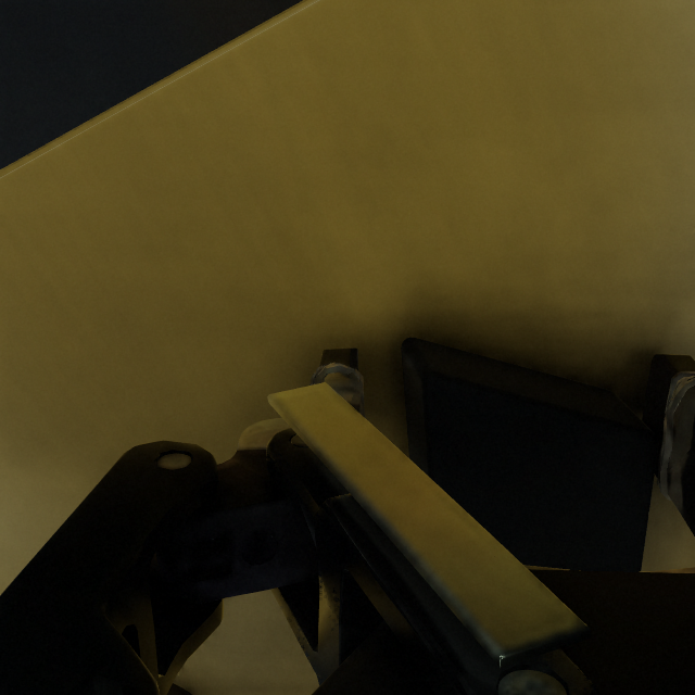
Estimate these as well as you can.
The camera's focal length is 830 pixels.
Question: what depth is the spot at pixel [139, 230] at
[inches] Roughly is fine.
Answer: About 6 in.

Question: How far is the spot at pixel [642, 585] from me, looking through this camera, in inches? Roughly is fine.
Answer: About 4 in.

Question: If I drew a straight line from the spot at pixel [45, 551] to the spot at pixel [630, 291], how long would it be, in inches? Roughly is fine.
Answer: About 5 in.

